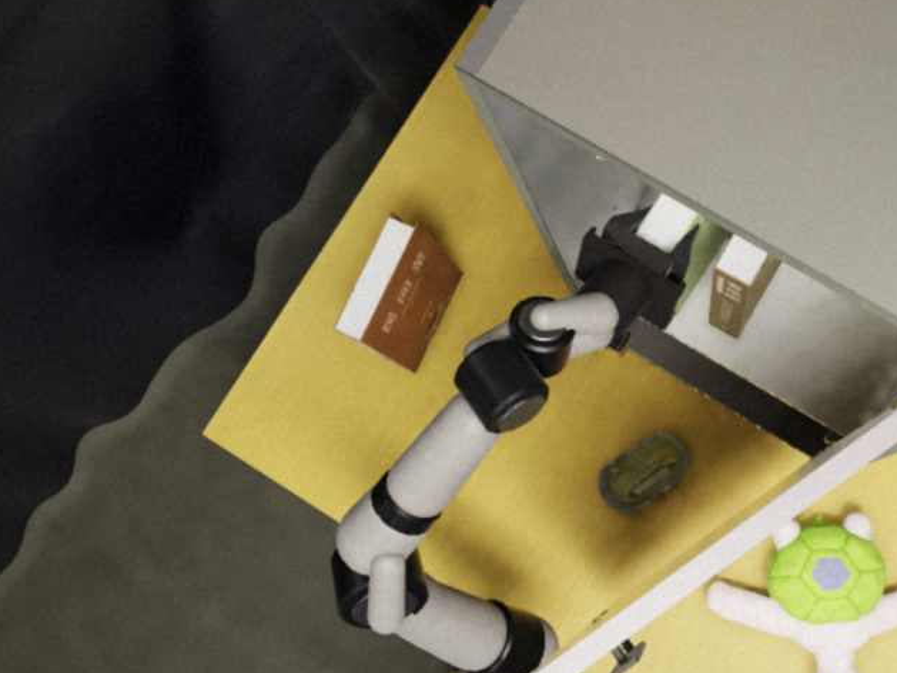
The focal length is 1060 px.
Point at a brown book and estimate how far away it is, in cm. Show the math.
Position in the image: (385, 311)
Edge pixels: (373, 352), (430, 236)
Size in pixels = sqrt((430 - 373)**2 + (352 - 236)**2) = 129 px
Actual size ~ 17.3 cm
Depth = focal length * actual size / size in pixels = 1060 * 17.3 / 129 = 142.2 cm
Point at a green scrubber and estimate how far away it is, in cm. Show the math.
Position in the image: (628, 469)
Edge pixels: (603, 499), (682, 446)
Size in pixels = sqrt((682 - 603)**2 + (499 - 446)**2) = 95 px
Actual size ~ 13.9 cm
Depth = focal length * actual size / size in pixels = 1060 * 13.9 / 95 = 155.1 cm
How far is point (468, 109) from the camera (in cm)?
165.9
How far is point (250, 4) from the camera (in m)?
1.881
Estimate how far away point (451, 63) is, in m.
1.671
